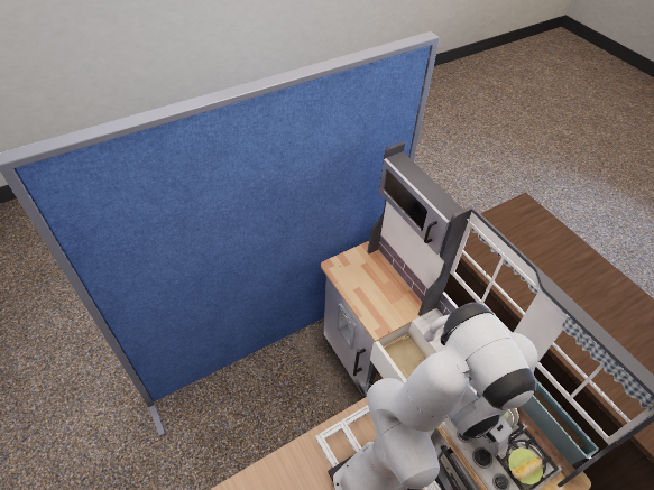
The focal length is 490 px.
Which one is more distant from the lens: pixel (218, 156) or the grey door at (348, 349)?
The grey door at (348, 349)
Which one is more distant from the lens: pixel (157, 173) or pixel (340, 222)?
Pixel (340, 222)
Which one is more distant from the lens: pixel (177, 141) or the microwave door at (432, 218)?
The microwave door at (432, 218)
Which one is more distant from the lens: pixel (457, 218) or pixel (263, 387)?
Pixel (263, 387)
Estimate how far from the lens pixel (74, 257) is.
1.34 m
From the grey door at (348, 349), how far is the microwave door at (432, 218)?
0.80 m
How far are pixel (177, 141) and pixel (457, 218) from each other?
0.79 m
